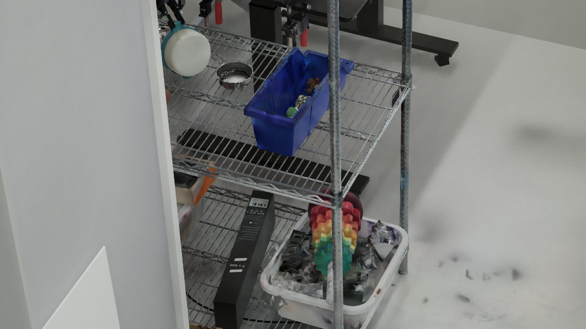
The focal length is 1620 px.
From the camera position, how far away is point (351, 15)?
14.543ft

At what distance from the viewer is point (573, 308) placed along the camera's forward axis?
15.083ft

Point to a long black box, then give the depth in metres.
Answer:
(237, 269), 4.401 metres

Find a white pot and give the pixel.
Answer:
[181, 51]

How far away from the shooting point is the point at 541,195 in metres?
4.969

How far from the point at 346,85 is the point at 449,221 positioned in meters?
0.749

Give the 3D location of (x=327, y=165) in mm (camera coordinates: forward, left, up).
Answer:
(4987, -107, -4)

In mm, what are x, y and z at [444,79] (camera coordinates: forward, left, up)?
(5429, -509, 288)

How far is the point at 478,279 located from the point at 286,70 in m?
0.981

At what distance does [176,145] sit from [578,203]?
4.773 ft

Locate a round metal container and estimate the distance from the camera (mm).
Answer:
(228, 73), 4304 mm

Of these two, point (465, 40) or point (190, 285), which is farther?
point (465, 40)

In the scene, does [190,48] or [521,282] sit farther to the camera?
[521,282]

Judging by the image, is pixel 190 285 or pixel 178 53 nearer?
pixel 178 53

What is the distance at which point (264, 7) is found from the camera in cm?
463.7

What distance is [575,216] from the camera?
16.048 ft

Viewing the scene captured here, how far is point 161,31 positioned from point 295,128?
67.9 cm

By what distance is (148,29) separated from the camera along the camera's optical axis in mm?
2887

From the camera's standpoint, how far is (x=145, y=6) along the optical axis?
2.855 metres

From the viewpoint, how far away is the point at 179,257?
3257 millimetres
